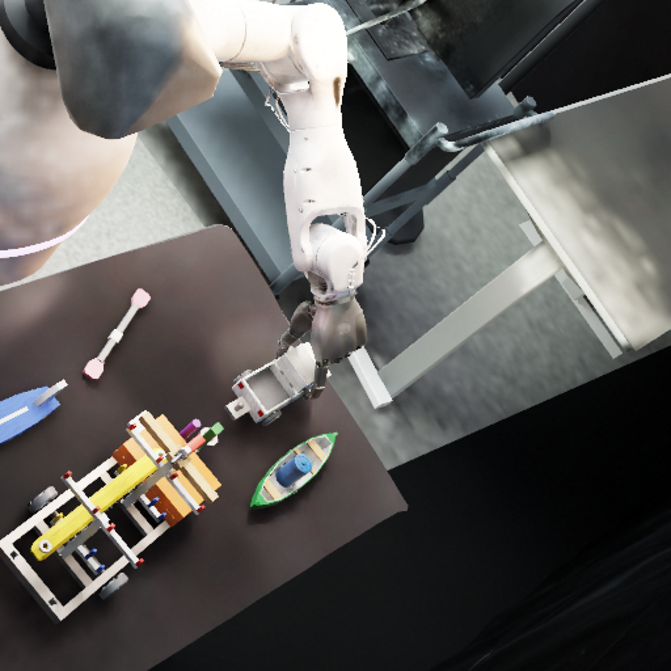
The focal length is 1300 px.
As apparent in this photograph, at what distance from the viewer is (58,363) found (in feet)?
6.41

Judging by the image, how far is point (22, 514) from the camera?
1794 mm

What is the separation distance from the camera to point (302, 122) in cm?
194.5

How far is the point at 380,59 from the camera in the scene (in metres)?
2.90

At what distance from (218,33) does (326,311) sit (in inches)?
18.43

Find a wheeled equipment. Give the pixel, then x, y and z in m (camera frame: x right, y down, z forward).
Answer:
(442, 22), at (0.237, -0.694, 2.877)

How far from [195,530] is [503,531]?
164.5 cm

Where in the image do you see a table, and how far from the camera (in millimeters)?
(615, 161), 3211 millimeters

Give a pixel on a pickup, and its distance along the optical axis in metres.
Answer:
[277, 384], 2.114 metres

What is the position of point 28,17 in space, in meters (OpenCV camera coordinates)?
(-0.356, -0.368, 1.495)

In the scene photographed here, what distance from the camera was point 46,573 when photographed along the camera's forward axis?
1.77 meters

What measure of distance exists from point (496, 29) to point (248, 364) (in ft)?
3.49

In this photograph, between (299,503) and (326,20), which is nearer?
(326,20)

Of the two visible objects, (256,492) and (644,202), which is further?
(644,202)

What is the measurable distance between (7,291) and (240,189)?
1.39 meters

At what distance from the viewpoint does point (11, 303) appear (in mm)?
1958

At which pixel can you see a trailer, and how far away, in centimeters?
[172,505], 185.7 centimeters

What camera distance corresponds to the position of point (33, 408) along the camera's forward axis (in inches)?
73.68

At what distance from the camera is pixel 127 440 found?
1864mm

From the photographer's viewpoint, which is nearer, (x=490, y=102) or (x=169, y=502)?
(x=169, y=502)

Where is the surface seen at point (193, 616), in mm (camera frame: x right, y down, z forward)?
(-204, 403, 1873)
